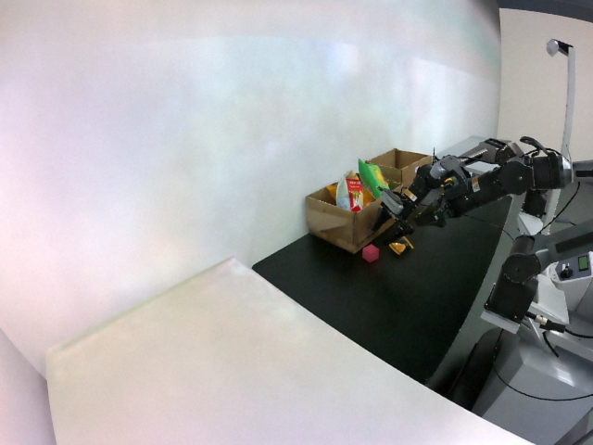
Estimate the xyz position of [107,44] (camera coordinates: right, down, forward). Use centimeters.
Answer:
(-37.6, -35.4, 38.4)

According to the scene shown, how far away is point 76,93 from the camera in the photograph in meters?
0.379

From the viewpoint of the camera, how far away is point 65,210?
1.421 ft

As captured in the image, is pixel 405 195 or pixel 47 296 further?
pixel 405 195

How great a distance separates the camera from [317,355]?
0.465m

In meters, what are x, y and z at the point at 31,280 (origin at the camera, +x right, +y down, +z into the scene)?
(-0.574, 0.126, 0.399)

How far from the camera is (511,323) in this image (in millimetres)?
421

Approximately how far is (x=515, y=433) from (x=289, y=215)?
109.9 centimetres

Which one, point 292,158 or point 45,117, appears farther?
point 292,158

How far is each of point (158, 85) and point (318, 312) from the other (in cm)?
64.1

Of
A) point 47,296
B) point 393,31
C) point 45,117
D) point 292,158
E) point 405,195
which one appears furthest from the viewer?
point 393,31

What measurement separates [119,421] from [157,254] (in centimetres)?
39.8

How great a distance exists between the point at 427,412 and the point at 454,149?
1.842m

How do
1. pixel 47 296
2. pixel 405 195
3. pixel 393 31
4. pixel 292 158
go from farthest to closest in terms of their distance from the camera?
pixel 393 31 > pixel 292 158 > pixel 405 195 > pixel 47 296

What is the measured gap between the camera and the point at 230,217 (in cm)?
74.4

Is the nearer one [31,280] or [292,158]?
[31,280]

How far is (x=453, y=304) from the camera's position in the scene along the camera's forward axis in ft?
2.023

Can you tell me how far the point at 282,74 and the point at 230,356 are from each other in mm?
712

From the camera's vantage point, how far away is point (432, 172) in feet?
1.517

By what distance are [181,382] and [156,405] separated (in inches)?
2.63

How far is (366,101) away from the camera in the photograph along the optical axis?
3.300ft

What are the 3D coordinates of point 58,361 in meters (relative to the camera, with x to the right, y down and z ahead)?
(-0.547, 0.319, 0.416)

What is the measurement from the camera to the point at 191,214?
2.158 ft
